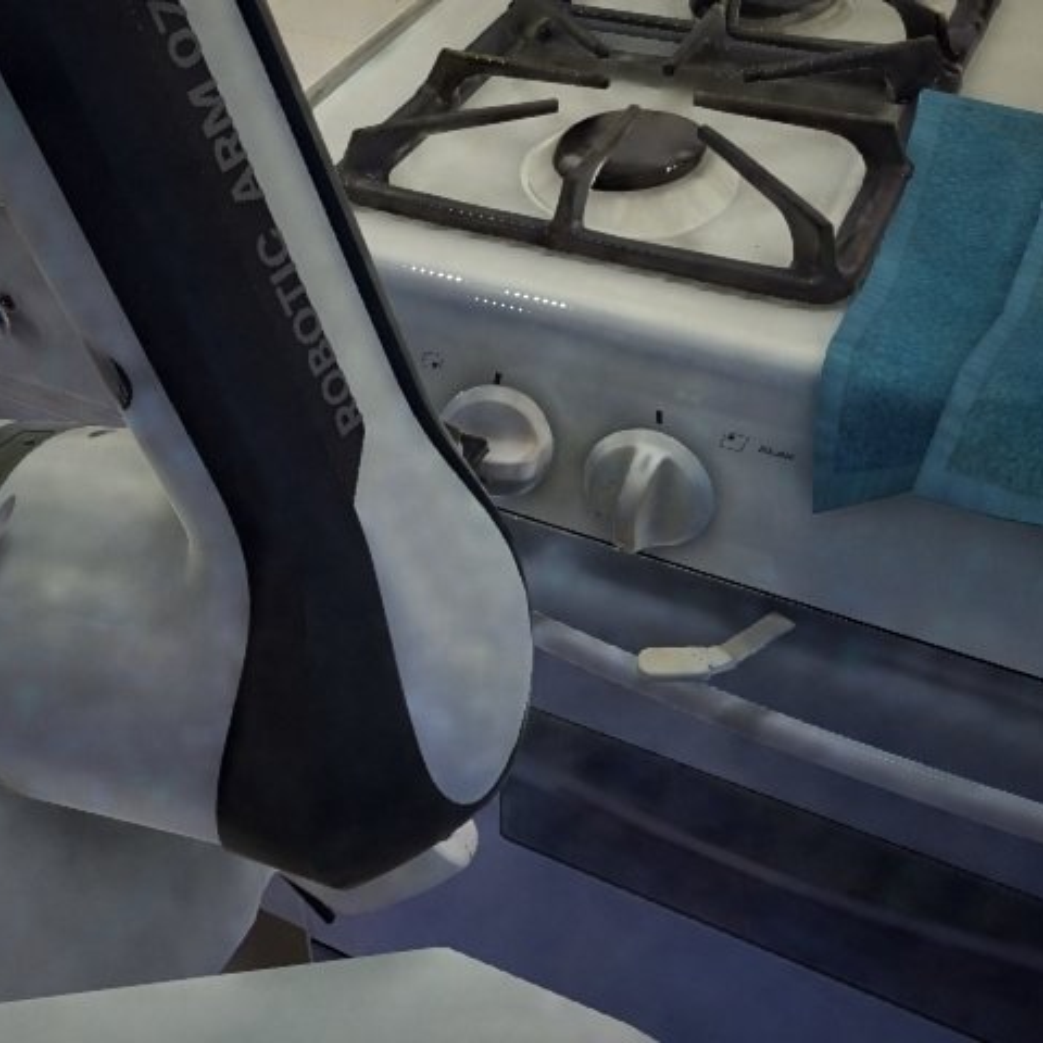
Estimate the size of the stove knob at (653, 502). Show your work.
Actual size ≈ 5.5 cm
Opposite edges: (629, 430), (667, 545)
Size in the image = √((667 − 629)² + (545 − 430)²) = 121 px
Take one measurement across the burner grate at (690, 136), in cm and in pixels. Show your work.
Actual size ≈ 26.0 cm
Opposite edges: (419, 87), (912, 177)
Size in the image = √((912 − 419)² + (177 − 87)²) = 501 px
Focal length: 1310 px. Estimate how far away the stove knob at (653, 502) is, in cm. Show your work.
Distance = focal length × actual size / size in the image = 1310 × 5.5 / 121 = 59.5 cm
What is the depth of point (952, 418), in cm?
48.7
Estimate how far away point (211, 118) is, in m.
0.21
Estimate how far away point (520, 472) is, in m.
0.58
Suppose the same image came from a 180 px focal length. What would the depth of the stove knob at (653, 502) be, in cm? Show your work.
Distance = focal length × actual size / size in the image = 180 × 5.5 / 121 = 8.2 cm
